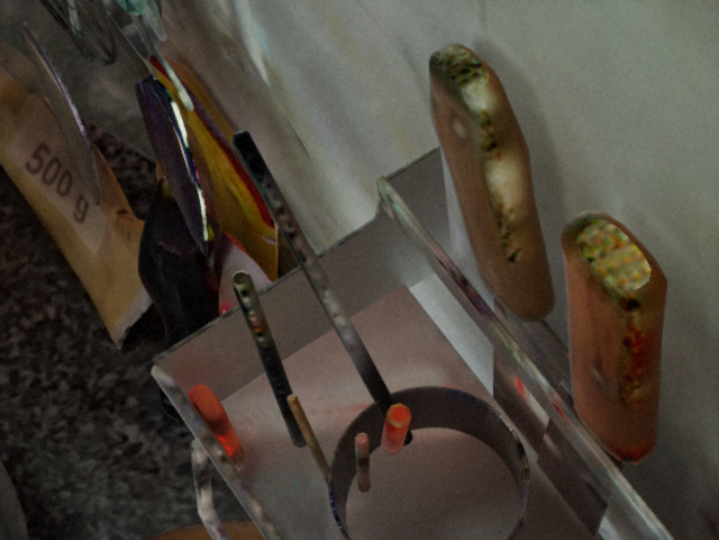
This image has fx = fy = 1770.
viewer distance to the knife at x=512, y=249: 59 centimeters
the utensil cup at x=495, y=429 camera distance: 68 centimeters
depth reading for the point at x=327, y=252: 68 centimeters
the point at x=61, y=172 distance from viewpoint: 124 centimeters
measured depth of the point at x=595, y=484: 64 centimeters
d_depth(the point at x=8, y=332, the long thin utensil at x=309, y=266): 58 centimeters
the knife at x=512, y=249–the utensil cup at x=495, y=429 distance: 11 centimeters
